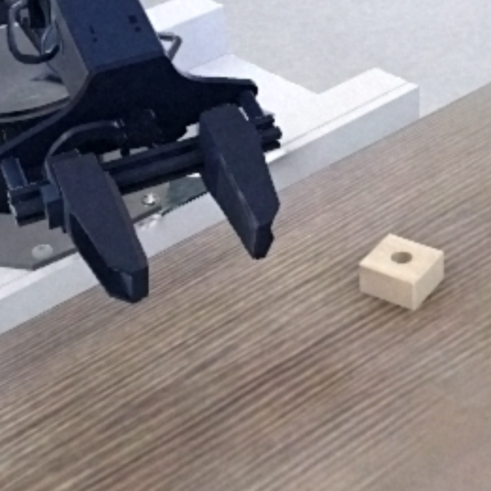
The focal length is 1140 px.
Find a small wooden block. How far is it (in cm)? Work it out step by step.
Location: (395, 262)
Endpoints: (365, 258), (437, 284)
Size in the image = √((437 − 365)² + (284 − 258)²) = 77 px
Physical size ≈ 3.6 cm
Depth = focal length × physical size / size in the image = 1140 × 3.6 / 77 = 53.3 cm
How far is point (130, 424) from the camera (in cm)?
47.3
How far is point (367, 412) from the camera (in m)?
0.47
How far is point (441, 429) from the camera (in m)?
0.46
